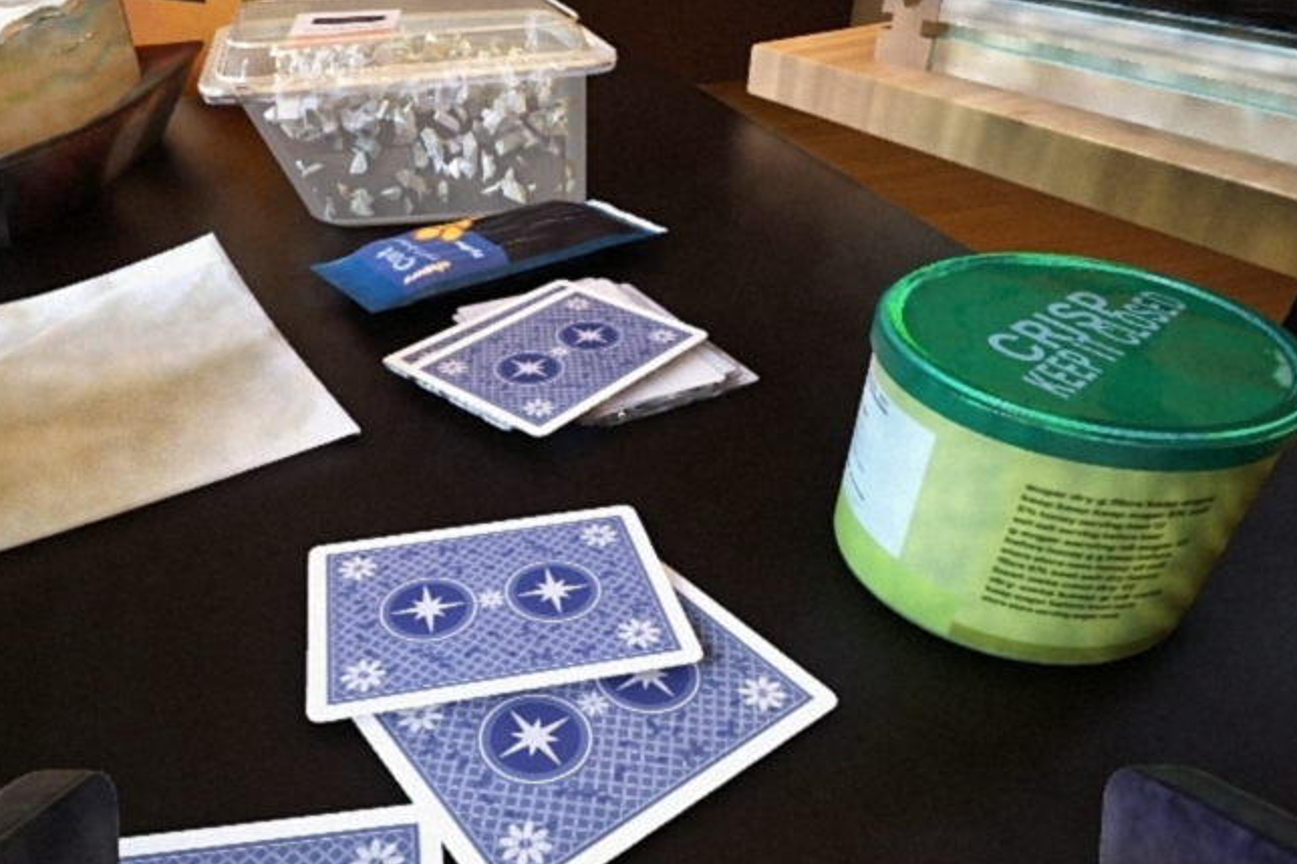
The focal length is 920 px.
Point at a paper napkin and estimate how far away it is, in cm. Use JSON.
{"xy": [196, 371], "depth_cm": 31.3}
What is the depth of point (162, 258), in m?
0.36
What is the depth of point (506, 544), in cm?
24.4
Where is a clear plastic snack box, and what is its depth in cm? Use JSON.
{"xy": [440, 61], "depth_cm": 39.6}
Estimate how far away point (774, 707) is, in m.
0.20
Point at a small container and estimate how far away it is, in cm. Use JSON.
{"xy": [927, 488], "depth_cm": 20.0}
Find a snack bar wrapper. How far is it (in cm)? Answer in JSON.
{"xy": [385, 274], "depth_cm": 35.2}
